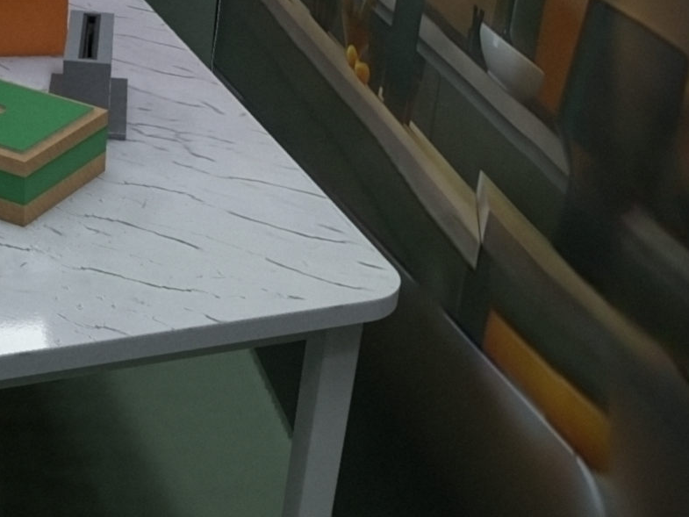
farther object (the point at <674, 295> | the orange box at <39, 6>) = orange box at <39, 6>
farther from lens, the point at <343, 168> or the point at <327, 464> = point at <343, 168>
lens-to-point at <263, 431> distance (feet) = 7.1
greater camera distance (the point at <504, 79>, the point at <383, 337>) = point at <383, 337>
est. distance the orange box at <39, 6> to the point at <674, 295> (feet) = 2.9
